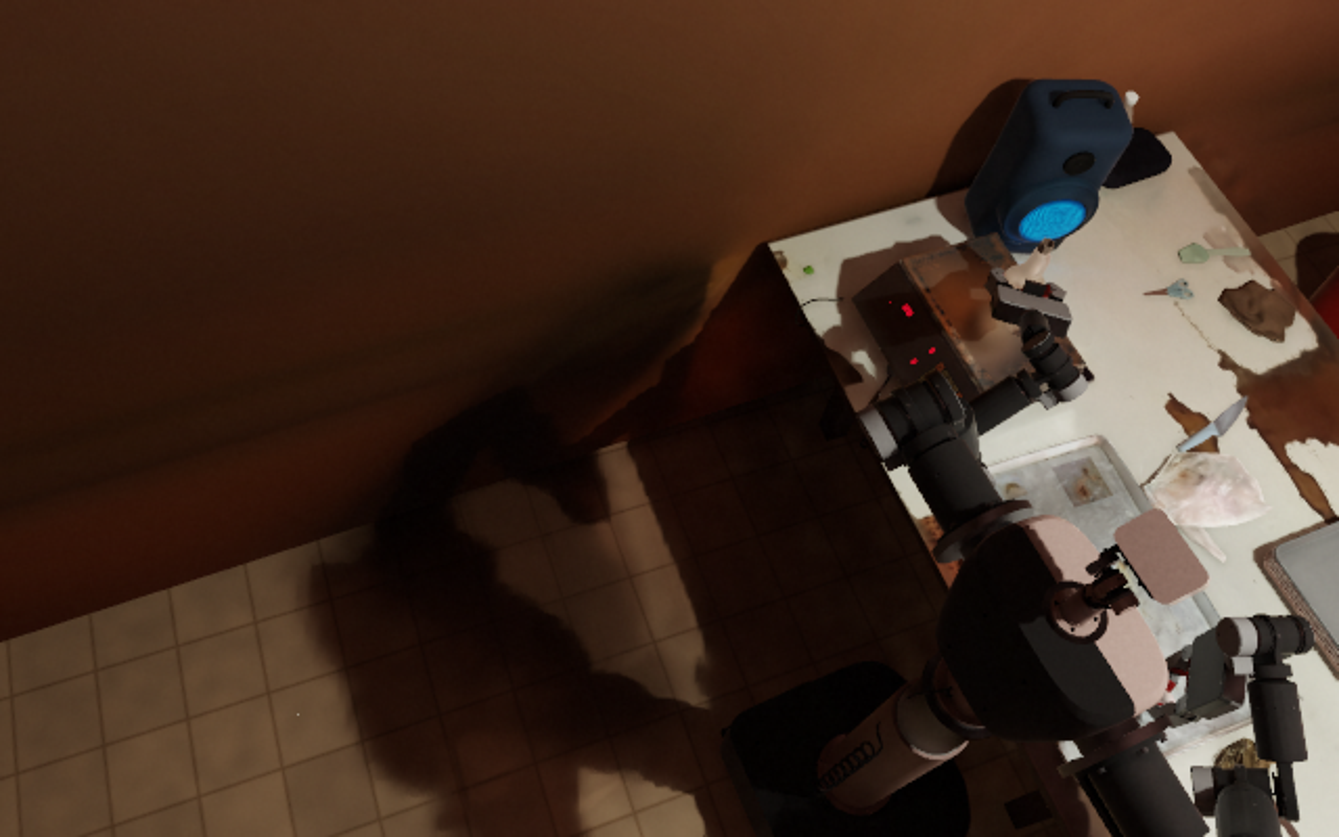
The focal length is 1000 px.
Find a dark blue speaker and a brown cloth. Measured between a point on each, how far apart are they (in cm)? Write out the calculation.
Dark blue speaker: at (1072, 141), depth ~ 214.2 cm
Brown cloth: at (1254, 312), depth ~ 242.3 cm
Offset in the image plane ~ 64.8 cm
Depth offset = 242.3 - 214.2 = 28.1 cm
Total distance = sqrt(offset in the image plane**2 + depth offset**2) = sqrt(64.8**2 + 28.1**2) = 70.6 cm
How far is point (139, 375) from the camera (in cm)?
198.5
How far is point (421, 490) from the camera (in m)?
2.86
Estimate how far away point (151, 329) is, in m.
1.89
